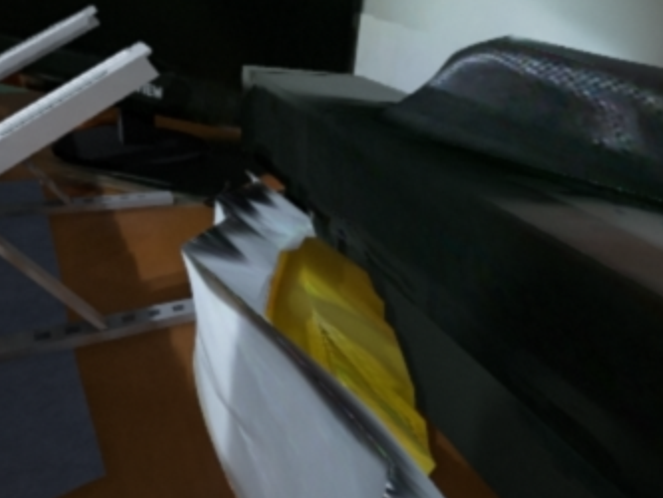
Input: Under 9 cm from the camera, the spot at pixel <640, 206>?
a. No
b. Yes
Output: a
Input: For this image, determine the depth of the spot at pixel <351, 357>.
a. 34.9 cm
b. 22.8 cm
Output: b
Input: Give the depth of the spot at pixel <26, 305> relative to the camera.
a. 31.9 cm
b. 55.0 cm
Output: a
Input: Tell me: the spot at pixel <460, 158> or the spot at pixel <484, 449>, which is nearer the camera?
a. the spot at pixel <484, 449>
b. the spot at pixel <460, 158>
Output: b
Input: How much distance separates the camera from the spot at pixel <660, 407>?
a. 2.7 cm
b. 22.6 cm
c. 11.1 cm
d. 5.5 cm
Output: c
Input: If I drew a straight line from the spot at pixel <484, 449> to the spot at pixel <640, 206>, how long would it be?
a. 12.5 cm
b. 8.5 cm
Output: a
